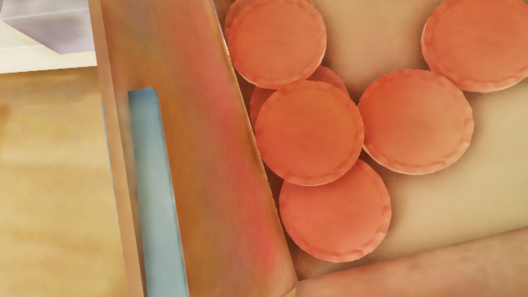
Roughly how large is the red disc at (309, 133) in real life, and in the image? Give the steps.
Real size ≈ 3.2 cm
Edges: (269, 96), (348, 169)
Size in the image = √((348 − 269)² + (169 − 96)²) = 108 px
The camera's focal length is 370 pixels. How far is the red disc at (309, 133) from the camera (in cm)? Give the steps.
Depth = focal length × real size / size in the image = 370 × 3.2 / 108 = 11.0 cm
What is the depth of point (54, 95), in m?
0.37
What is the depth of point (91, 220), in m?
0.33
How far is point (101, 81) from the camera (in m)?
0.07
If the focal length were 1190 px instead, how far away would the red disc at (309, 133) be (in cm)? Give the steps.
Depth = focal length × real size / size in the image = 1190 × 3.2 / 108 = 35.3 cm
